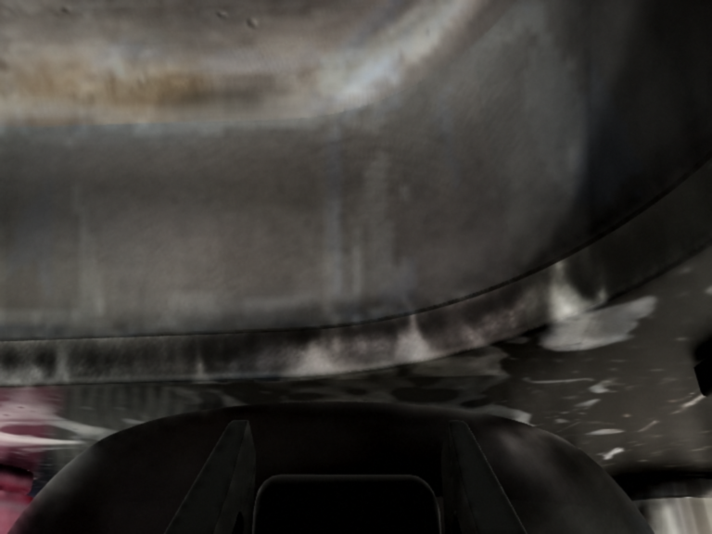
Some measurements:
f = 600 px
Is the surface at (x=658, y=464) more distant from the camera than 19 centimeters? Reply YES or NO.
YES
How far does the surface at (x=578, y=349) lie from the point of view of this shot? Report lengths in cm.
21.9
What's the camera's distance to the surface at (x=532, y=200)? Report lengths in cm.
21.5
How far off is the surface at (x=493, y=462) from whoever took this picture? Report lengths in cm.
17.6
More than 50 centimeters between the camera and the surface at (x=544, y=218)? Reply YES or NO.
NO
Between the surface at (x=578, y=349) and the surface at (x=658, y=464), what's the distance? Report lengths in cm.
27.2
